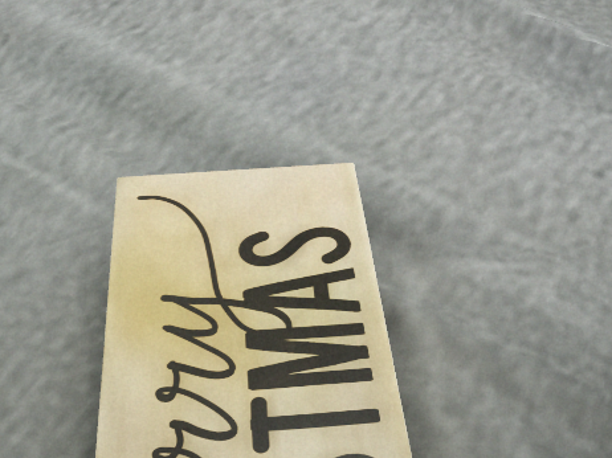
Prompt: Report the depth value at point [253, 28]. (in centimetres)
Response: 28.2

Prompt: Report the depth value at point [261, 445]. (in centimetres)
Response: 15.2

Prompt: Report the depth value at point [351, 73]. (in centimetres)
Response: 26.8

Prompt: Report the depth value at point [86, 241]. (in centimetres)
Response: 21.8

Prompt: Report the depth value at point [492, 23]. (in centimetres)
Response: 28.2

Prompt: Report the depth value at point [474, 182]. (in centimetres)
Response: 23.3

